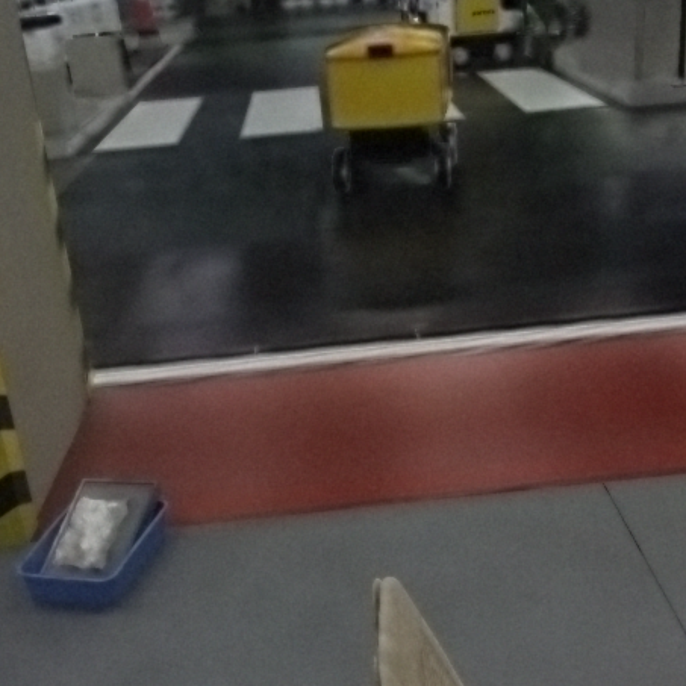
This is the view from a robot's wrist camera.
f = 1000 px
Is the crumpled white packet at (x=97, y=545) more than 0.9 meters from where the picture was taken?
yep
What's the camera depth reading for the surface at (x=188, y=674) in metres? Tell me briefly.
Roughly 1.79 meters.
Need depth of the blue bin at (x=111, y=592) from the camera. I need it in metres. Answer in a sentence.
I'd say 1.97 meters.
